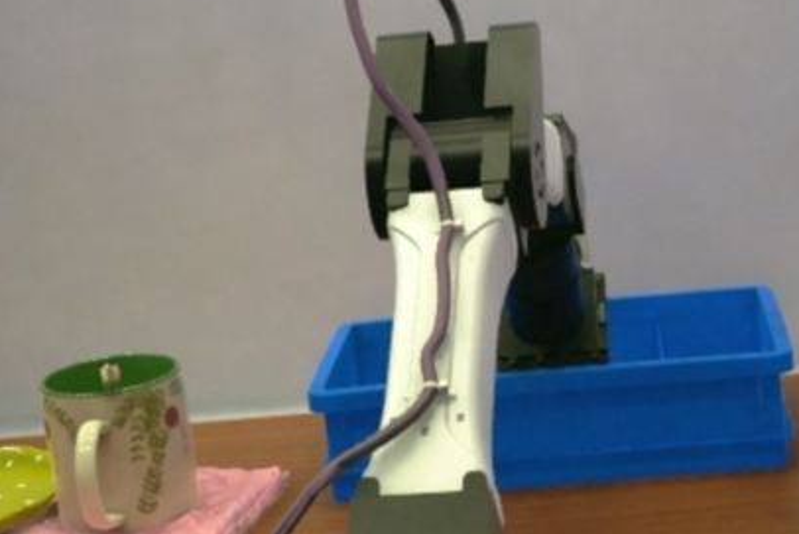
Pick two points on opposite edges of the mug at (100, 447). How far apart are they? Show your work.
Real size ≈ 10.3 cm
Endpoints: (49, 456), (192, 432)
Apparent size = √((192 - 49)² + (456 - 432)²) = 145 px
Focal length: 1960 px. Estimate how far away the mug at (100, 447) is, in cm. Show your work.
Distance from the camera = focal length · real size / apparent size = 1960 · 10.3 / 145 = 139.2 cm
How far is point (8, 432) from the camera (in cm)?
173.5
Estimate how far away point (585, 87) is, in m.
1.62
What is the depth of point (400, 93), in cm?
107.4
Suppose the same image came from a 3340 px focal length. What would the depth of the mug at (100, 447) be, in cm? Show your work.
Distance from the camera = focal length · real size / apparent size = 3340 · 10.3 / 145 = 237.3 cm
